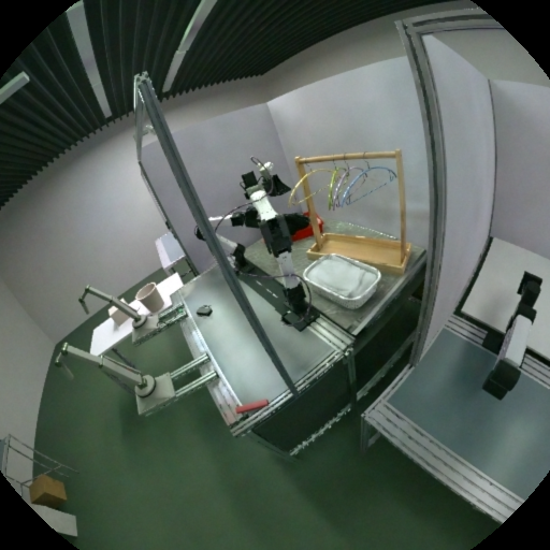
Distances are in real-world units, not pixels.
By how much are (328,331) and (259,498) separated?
129.3 cm

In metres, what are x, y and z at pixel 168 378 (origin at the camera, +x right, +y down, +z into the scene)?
(-0.474, 0.460, 0.887)

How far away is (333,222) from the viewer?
1670 mm

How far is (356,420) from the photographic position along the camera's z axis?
52.25 inches

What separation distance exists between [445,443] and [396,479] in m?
0.929

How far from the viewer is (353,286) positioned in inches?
37.65

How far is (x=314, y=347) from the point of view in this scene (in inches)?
34.72

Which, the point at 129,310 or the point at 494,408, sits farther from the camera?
the point at 129,310

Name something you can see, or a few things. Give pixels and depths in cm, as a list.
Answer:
- wooden clothes rack (339, 244): 139.9 cm
- white cloth (338, 276): 103.7 cm
- white basket (361, 265): 106.2 cm

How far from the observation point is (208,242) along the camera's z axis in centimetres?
39.1

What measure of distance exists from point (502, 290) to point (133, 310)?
1959 mm

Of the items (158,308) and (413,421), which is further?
(158,308)

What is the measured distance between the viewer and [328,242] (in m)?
1.461

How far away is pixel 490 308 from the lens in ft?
2.213

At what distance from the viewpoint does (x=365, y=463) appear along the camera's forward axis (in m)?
1.056

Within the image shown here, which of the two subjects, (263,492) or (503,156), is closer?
(503,156)

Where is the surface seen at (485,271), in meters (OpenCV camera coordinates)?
(1.045, -0.019, 0.824)

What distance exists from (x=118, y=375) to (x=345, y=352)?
0.903 metres
